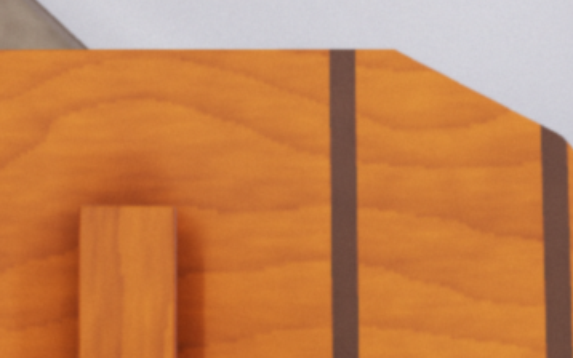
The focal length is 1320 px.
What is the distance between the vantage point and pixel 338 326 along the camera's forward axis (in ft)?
0.494

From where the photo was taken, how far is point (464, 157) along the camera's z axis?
15.2 centimetres

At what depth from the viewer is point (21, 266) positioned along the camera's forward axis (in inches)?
5.84

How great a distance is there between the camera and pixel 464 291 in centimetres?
15.2

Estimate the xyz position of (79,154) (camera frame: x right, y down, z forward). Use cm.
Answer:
(-2.4, -0.3, 14.9)

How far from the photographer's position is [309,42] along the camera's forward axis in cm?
38.2

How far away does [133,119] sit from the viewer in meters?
0.150

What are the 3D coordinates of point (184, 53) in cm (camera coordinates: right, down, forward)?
(-1.2, -1.4, 15.0)

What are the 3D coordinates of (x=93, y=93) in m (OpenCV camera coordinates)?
(-0.022, -0.010, 0.149)

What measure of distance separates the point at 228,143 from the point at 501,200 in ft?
0.104

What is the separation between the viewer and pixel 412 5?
0.407m

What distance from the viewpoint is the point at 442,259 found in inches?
5.97

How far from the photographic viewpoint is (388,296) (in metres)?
0.151
